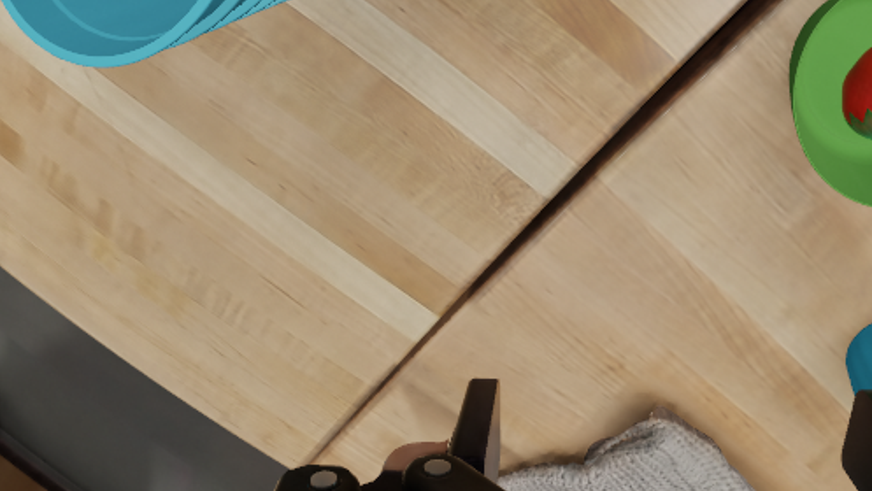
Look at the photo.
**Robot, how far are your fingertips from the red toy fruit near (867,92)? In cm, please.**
I'd put it at 22.0 centimetres.

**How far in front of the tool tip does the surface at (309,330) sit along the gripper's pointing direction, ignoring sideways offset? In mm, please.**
251 millimetres forward.

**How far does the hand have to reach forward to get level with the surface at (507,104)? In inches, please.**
The surface at (507,104) is 8.4 inches ahead.

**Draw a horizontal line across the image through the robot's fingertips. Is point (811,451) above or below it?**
Point (811,451) appears below the robot's fingertips in the image.

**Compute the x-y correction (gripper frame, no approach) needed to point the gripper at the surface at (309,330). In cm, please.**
Shift 19.2 centimetres left and 7.8 centimetres down.

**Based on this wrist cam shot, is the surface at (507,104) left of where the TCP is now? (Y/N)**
Y

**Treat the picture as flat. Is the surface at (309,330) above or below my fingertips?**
In the picture, the surface at (309,330) is above the fingertips.

